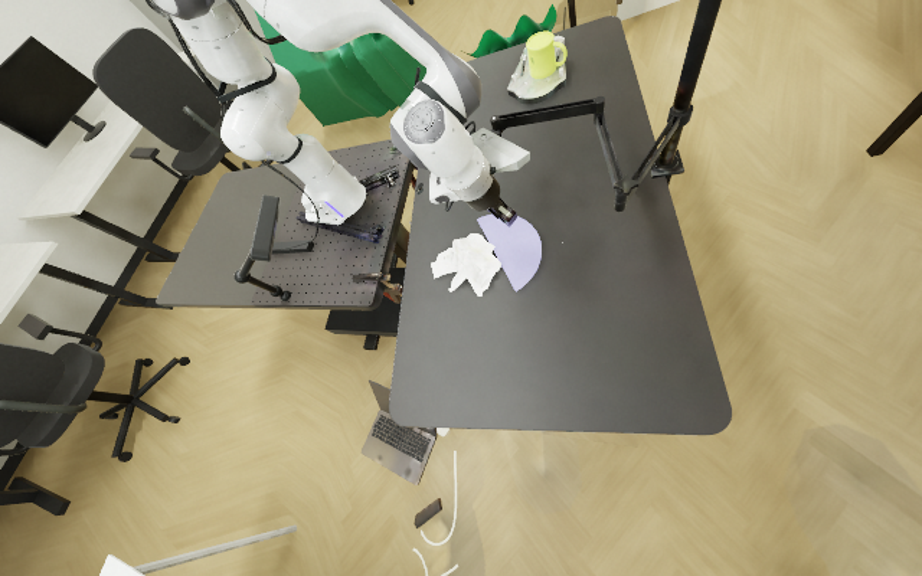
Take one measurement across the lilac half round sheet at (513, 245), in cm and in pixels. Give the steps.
Actual span ≈ 12.2 cm
Edges: (495, 255), (537, 233)
Span in pixels = √((537 − 495)² + (255 − 233)²) = 47 px
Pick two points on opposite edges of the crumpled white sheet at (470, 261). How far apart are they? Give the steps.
Actual span ≈ 15.6 cm
Edges: (450, 286), (487, 241)
Span in pixels = √((487 − 450)² + (286 − 241)²) = 58 px
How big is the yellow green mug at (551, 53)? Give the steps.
Actual span ≈ 11.5 cm
Edges: (529, 57), (567, 51)
Span in pixels = √((567 − 529)² + (57 − 51)²) = 38 px
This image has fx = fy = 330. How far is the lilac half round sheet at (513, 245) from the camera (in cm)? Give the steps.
Distance from the camera = focal length × actual span ÷ span in pixels = 330 × 12.2 ÷ 47 = 85.7 cm
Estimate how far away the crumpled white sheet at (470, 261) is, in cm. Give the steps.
Distance from the camera = focal length × actual span ÷ span in pixels = 330 × 15.6 ÷ 58 = 88.8 cm
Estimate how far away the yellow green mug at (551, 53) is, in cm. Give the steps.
Distance from the camera = focal length × actual span ÷ span in pixels = 330 × 11.5 ÷ 38 = 99.9 cm
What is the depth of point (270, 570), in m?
1.458
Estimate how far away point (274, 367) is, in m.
1.922
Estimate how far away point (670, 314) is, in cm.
69.1
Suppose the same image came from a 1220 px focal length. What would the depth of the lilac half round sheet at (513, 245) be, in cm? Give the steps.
Distance from the camera = focal length × actual span ÷ span in pixels = 1220 × 12.2 ÷ 47 = 316.7 cm
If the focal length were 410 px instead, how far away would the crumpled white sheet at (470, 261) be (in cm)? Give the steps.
Distance from the camera = focal length × actual span ÷ span in pixels = 410 × 15.6 ÷ 58 = 110.3 cm
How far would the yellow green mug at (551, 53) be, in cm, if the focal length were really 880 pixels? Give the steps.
Distance from the camera = focal length × actual span ÷ span in pixels = 880 × 11.5 ÷ 38 = 266.3 cm
